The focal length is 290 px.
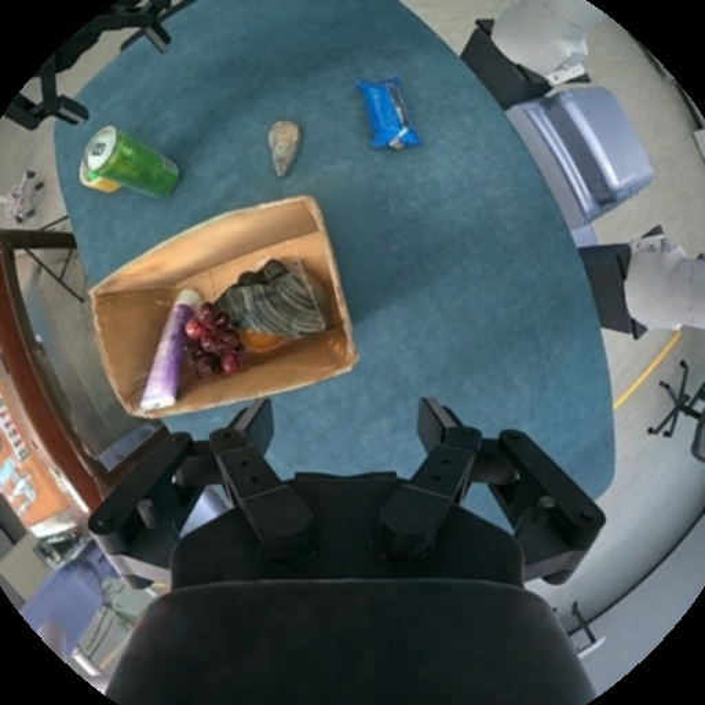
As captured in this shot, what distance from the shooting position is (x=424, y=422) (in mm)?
135

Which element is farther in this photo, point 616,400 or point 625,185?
point 616,400

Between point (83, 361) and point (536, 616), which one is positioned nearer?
point (536, 616)

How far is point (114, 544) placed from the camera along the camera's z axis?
4.4 centimetres

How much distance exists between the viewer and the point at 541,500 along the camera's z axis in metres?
0.060

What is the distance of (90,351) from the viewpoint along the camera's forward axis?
1.115 metres

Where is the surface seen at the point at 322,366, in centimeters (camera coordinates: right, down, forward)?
(-2.4, 1.2, 23.5)

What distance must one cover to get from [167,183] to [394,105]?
314mm

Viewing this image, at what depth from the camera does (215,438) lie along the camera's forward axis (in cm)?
9.7

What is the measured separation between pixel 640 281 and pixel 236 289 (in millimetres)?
615

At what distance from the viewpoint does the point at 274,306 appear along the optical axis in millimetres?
290

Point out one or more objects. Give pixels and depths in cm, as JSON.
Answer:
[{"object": "small teardrop-shaped container", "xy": [285, 131], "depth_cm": 29.3}, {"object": "blue snack packet", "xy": [393, 113], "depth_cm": 26.9}, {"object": "dark red grapes", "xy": [219, 350], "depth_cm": 26.6}, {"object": "green can", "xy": [103, 153], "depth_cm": 17.7}]

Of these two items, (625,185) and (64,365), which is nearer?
(625,185)

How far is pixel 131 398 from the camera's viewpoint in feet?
0.770

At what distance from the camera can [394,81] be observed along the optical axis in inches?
10.53

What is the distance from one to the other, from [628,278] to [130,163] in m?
0.752

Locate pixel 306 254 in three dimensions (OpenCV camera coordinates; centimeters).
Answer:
(-5.6, -11.9, 33.7)

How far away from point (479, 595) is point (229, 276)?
382mm
